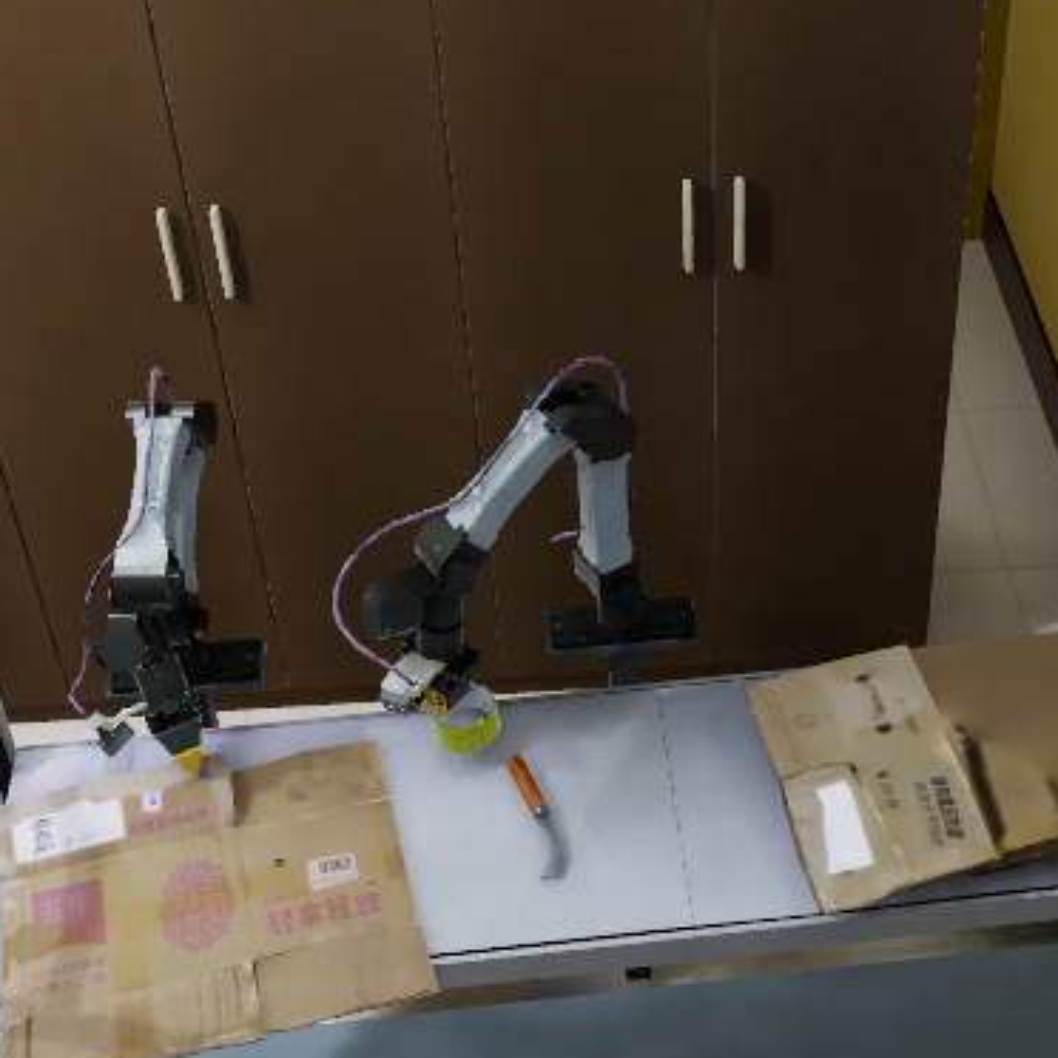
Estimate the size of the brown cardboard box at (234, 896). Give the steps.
Actual size ≈ 48.3 cm
Edges: (0, 951), (403, 857)
Size in the image = √((403 - 0)² + (951 - 857)²) = 414 px
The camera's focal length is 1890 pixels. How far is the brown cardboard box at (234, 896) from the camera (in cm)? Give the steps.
Depth = focal length · actual size / size in the image = 1890 · 48.3 / 414 = 220.5 cm
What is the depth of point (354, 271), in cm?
296.3
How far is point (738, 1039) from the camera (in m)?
2.89
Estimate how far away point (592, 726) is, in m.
2.50
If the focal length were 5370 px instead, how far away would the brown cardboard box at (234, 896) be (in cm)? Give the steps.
Depth = focal length · actual size / size in the image = 5370 · 48.3 / 414 = 626.5 cm
